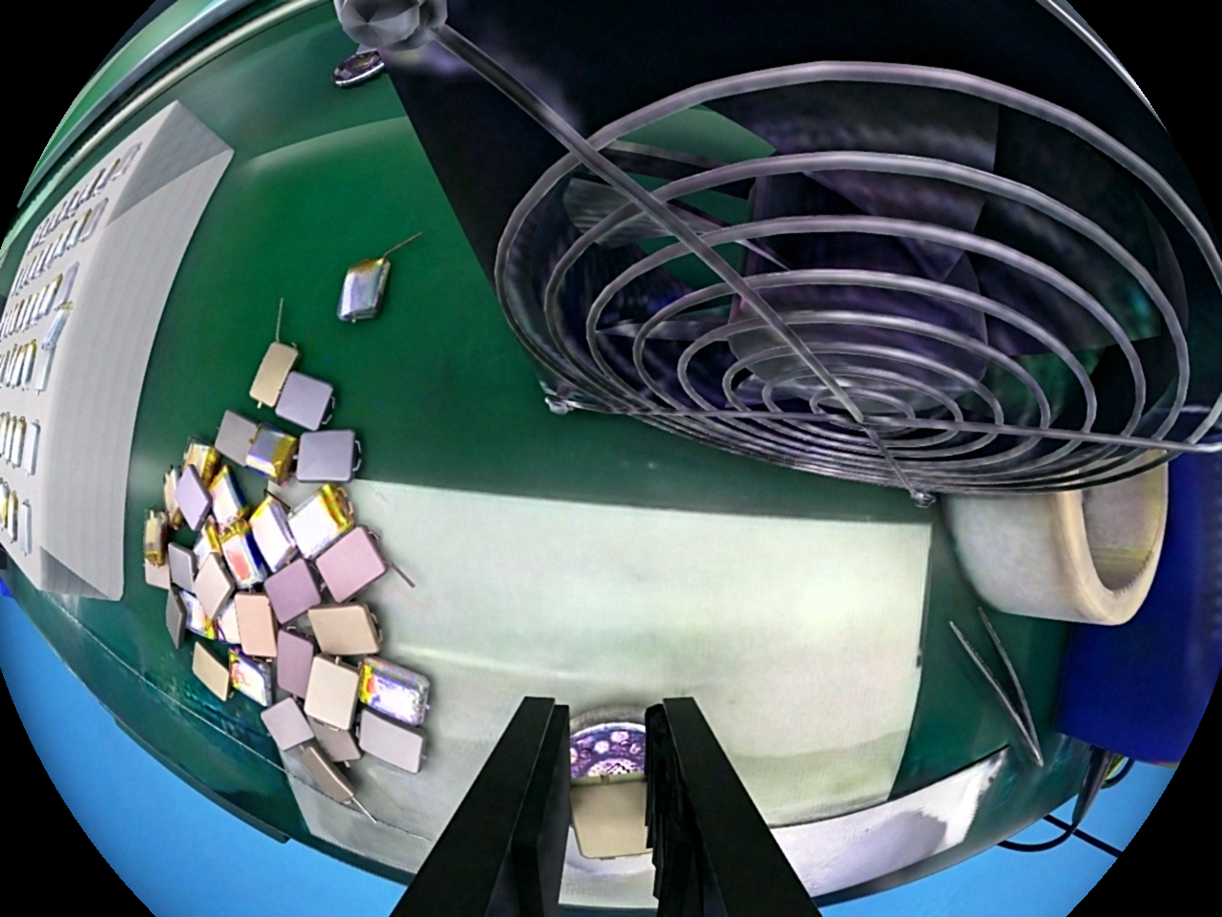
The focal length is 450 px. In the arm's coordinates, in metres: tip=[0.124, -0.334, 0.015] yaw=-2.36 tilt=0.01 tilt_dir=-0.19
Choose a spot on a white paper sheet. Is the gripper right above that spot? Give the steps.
White paper sheet: pixel (947, 800)
Spot straight below the gripper: (610, 693)
Offset right in the image ≈ 0.138 m
Offset up in the image ≈ -0.072 m
Image right, in the arm's axes = (cos(yaw), sin(yaw)) = (cos(-2.36), sin(-2.36)) = (-0.710, -0.704)
Image up, in the arm's axes = (-sin(yaw), cos(yaw)) = (0.704, -0.710)
Move = offset right × image right + offset up × image up = 0.138 × (-0.710, -0.704) + (-0.072) × (0.704, -0.710) = (-0.149, -0.046) m
Target = tip + move = (0.124, -0.334) + (-0.149, -0.046) = (-0.025, -0.380) m
Length of the move = √((-0.149)² + (-0.046)²) = 0.156 m
Lined up (within 0.02 m)? 0.156 ≥ 0.02, so no
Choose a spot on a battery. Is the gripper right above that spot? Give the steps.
Battery: pixel (331, 509)
Spot straight below the gripper: (610, 693)
Offset right in the image ≈ -0.089 m
Offset up in the image ≈ 0.053 m
Image right, in the arm's axes = (cos(yaw), sin(yaw)) = (cos(-2.36), sin(-2.36)) = (-0.710, -0.704)
Image up, in the arm's axes = (-sin(yaw), cos(yaw)) = (0.704, -0.710)
Move = offset right × image right + offset up × image up = -0.089 × (-0.710, -0.704) + 0.053 × (0.704, -0.710) = (0.101, 0.025) m
Target = tip + move = (0.124, -0.334) + (0.101, 0.025) = (0.225, -0.309) m
Length of the move = √(0.101² + 0.025²) = 0.104 m
Lined up (within 0.02 m)? 0.104 ≥ 0.02, so no
